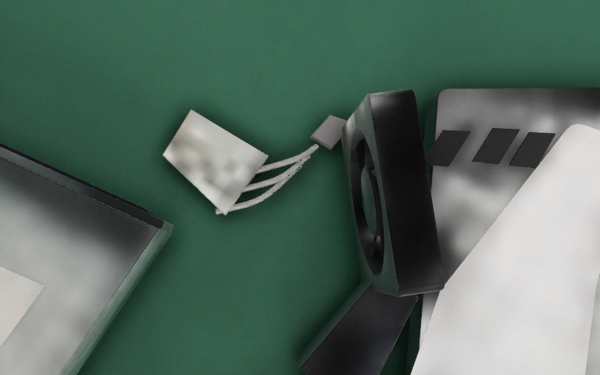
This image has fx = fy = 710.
Range to the white connector at (215, 151)? (in cm)
=> 26.3
Depth-wise, which is further back, the small case fan at (413, 251) or pixel (73, 57)?
=> pixel (73, 57)
How far apart are the white connector at (215, 151) and pixel (151, 296) in real space, point to point? (in cm)
=> 5.8
Is pixel (178, 271) nearer to the point the photo was taken from than pixel (403, 227)? Yes or no?
=> no
What's the range from the camera to pixel (582, 162)? (in cm)
=> 26.2
